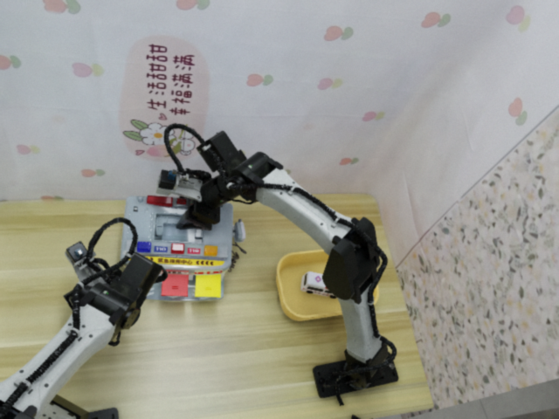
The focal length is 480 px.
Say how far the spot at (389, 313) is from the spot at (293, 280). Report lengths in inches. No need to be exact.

10

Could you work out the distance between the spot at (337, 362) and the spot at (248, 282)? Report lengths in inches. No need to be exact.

11

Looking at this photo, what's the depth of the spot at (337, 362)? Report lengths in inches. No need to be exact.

43

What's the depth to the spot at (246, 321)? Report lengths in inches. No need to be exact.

44

